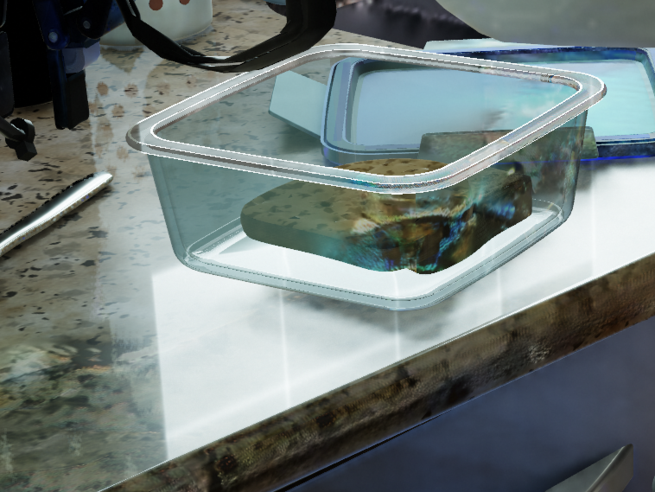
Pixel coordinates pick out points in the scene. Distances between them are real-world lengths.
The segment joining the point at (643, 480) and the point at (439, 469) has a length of 15 cm.
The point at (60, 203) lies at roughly 112 cm from the camera.
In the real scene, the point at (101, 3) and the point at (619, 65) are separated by 35 cm, point to point.
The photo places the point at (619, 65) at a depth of 128 cm.
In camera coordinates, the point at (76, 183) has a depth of 115 cm.
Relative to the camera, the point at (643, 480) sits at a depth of 110 cm.
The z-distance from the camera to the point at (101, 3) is 104 cm.
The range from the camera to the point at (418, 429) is 97 cm.
